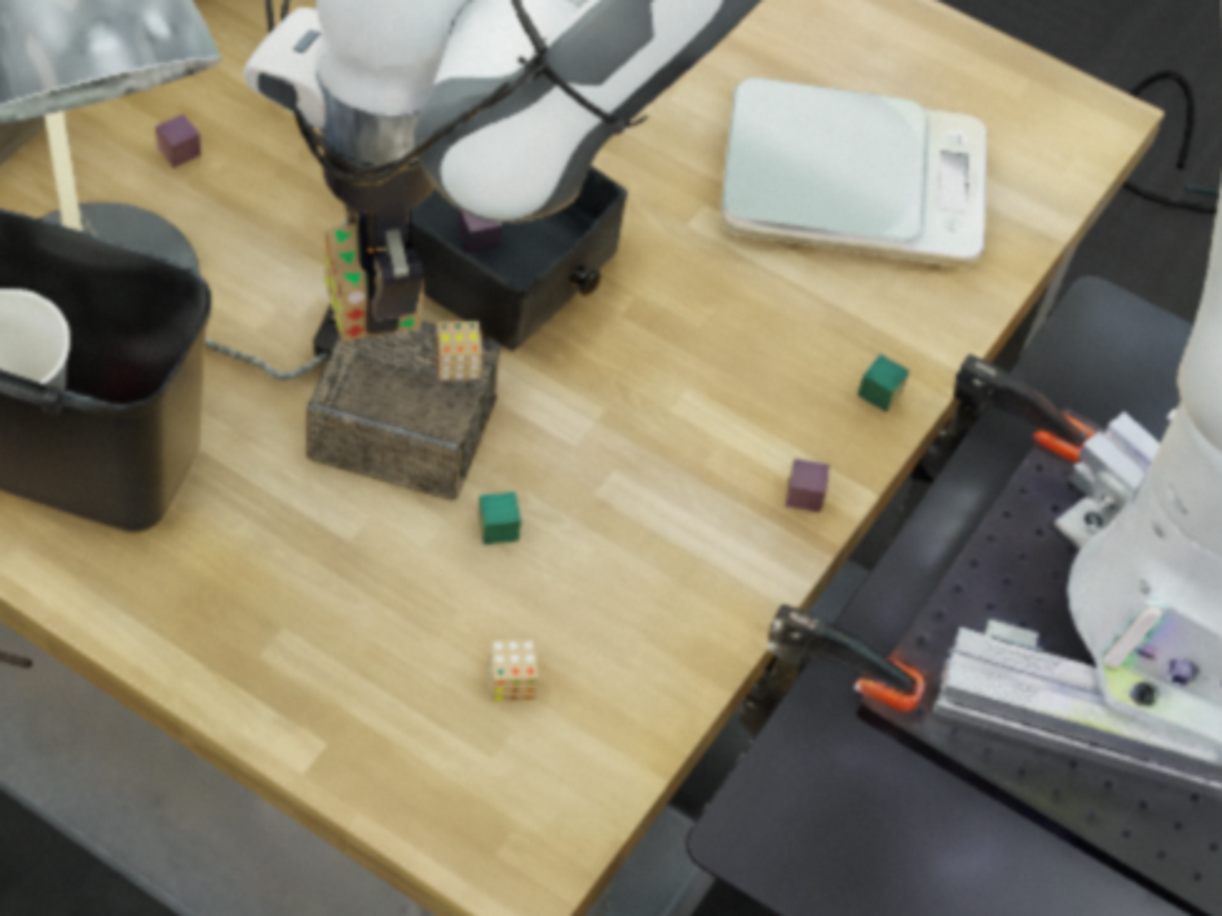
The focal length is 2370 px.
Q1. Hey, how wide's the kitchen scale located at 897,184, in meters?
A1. 0.20 meters.

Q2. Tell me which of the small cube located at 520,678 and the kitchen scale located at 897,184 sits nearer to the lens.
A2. The small cube.

